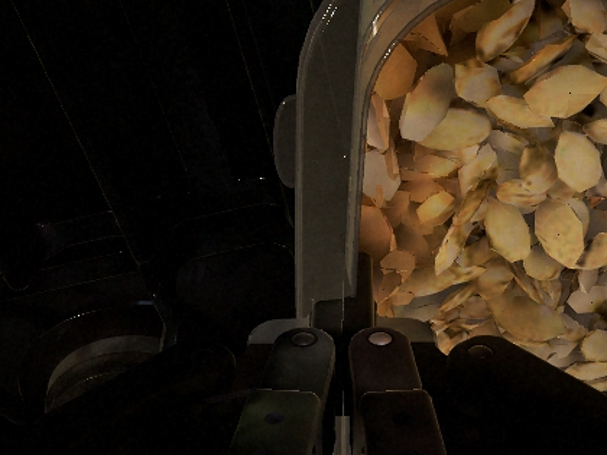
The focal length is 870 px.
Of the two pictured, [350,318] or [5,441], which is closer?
[5,441]

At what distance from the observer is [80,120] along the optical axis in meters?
0.302

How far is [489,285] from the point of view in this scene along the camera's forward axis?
23.7 cm

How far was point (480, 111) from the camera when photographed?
0.194 metres

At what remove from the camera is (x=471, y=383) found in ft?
0.499

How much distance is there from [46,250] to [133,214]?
5.2 cm

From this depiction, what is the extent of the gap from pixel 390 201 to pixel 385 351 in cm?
6.2

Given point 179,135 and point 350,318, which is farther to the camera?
point 179,135

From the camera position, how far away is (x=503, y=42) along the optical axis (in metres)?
0.178

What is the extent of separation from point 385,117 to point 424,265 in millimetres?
58

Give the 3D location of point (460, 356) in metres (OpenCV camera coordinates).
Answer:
(0.029, 0.023, 0.156)

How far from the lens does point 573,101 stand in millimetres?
185

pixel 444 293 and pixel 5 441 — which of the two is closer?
pixel 5 441

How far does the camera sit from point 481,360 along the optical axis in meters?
0.154

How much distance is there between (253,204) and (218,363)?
210 mm

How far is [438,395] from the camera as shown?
15.6cm

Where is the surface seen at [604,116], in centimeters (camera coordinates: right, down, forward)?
(7.1, -2.6, 20.1)
